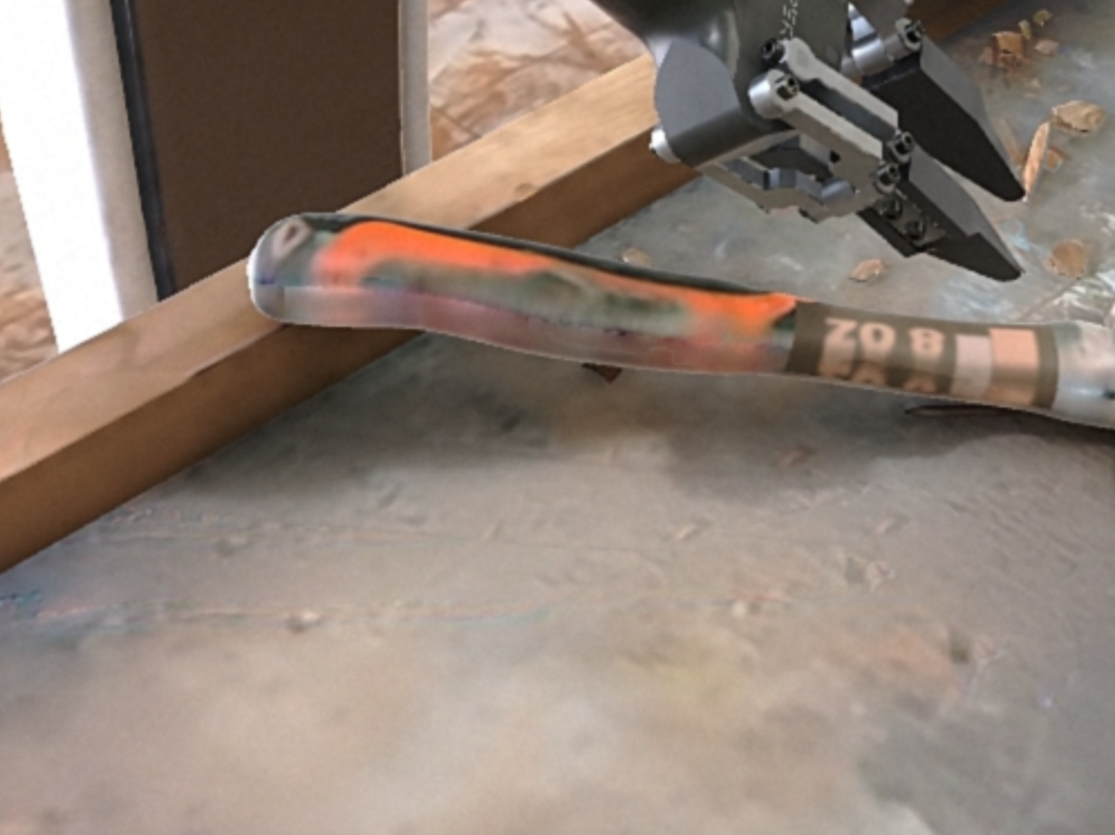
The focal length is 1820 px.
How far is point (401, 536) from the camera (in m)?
0.529
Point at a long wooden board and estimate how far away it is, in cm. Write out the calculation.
Location: (173, 383)
Opposite edges: (2, 382), (83, 525)
Size in the image = √((83 − 2)² + (525 − 382)²) = 164 px
True size ≈ 4.9 cm
Depth = focal length × true size ÷ size in the image = 1820 × 4.9 ÷ 164 = 54.4 cm
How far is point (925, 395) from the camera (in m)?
0.538
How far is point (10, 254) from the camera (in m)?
1.909
